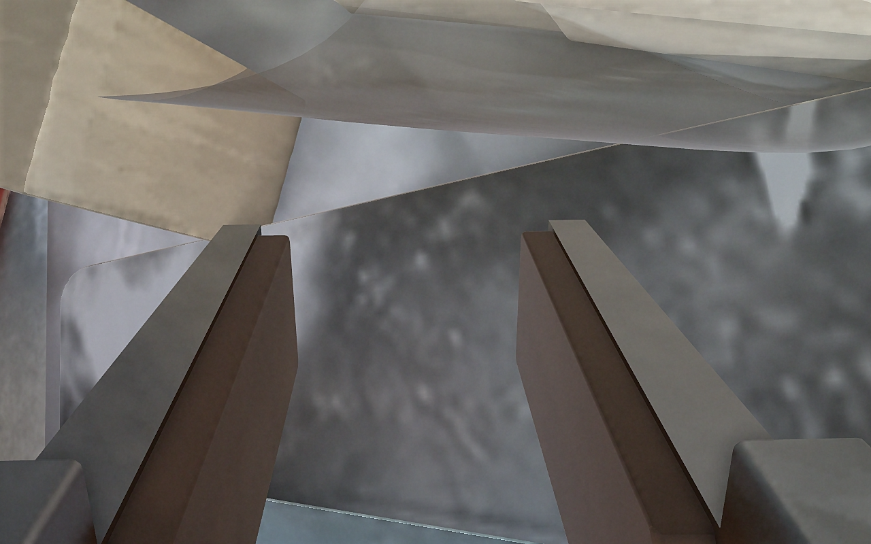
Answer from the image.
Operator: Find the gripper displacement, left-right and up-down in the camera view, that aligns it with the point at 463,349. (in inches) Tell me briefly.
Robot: 0.5 inches to the right and 2.1 inches down, roughly.
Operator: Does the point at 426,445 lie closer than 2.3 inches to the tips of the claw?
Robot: Nope.
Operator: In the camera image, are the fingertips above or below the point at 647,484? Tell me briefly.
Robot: In the camera image, the fingertips are above the point at 647,484.
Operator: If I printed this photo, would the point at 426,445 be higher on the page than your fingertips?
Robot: Nope.
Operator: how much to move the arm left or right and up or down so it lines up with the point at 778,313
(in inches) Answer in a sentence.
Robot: Move 2.9 inches to the right and 1.3 inches down to align with the point at 778,313.
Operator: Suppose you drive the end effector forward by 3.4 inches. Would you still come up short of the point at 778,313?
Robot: Nope.
